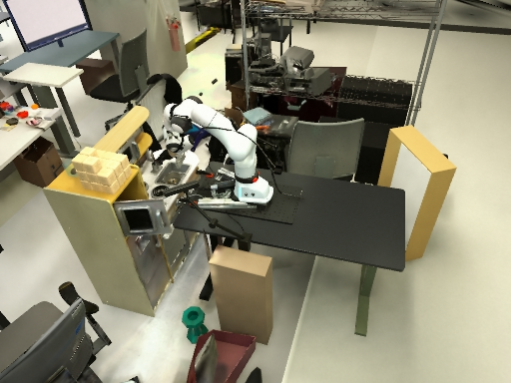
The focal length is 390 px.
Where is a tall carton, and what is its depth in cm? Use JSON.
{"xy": [233, 270], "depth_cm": 195.6}
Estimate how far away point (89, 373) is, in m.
1.79
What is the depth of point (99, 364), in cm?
230.9
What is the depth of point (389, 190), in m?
2.31
